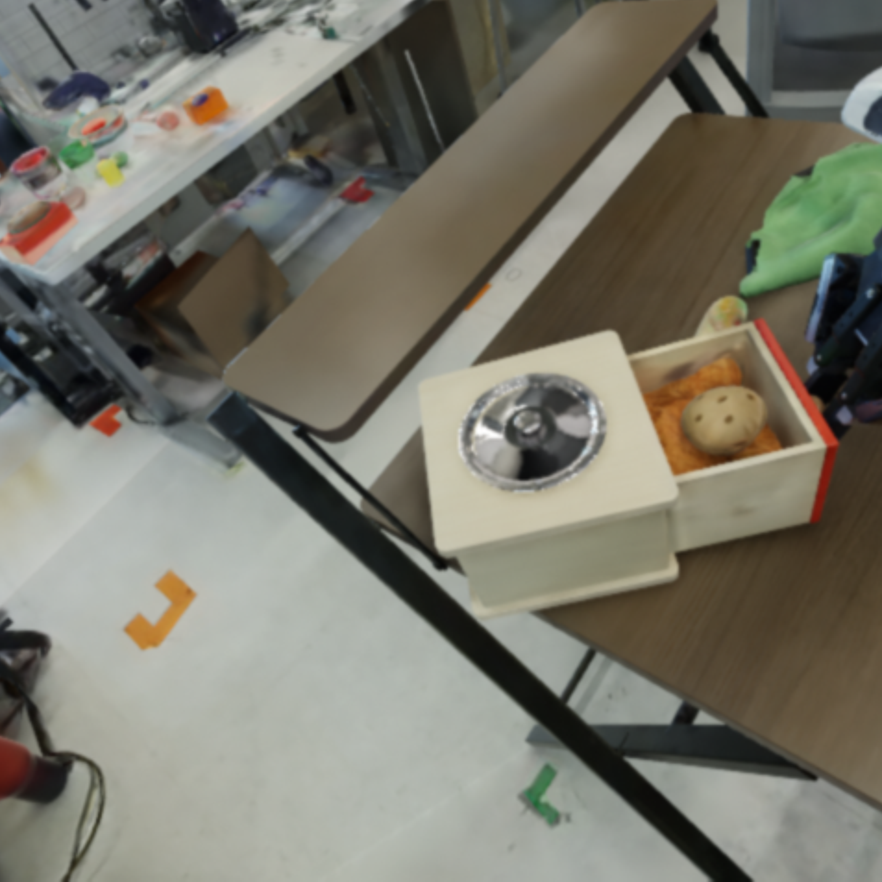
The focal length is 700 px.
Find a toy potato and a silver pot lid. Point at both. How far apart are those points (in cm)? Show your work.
Toy potato: at (729, 424), depth ≈ 44.3 cm
Silver pot lid: at (507, 437), depth ≈ 46.2 cm
Difference across the image ≈ 13.9 cm
Depth difference = 46.2 - 44.3 = 1.9 cm
Distance = sqrt(difference across the image^2 + depth difference^2) = sqrt(13.9^2 + 1.9^2) = 14.0 cm
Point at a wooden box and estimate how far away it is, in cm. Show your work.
Position in the image: (629, 531)
Edge pixels: (430, 500), (822, 416)
Size in the image = sqrt((822 - 430)^2 + (500 - 416)^2) = 401 px
Actual size ≈ 24.6 cm
Depth = focal length * actual size / size in the image = 700 * 24.6 / 401 = 42.9 cm
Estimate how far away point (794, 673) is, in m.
0.431
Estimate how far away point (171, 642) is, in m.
1.445
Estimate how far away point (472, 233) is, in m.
0.594
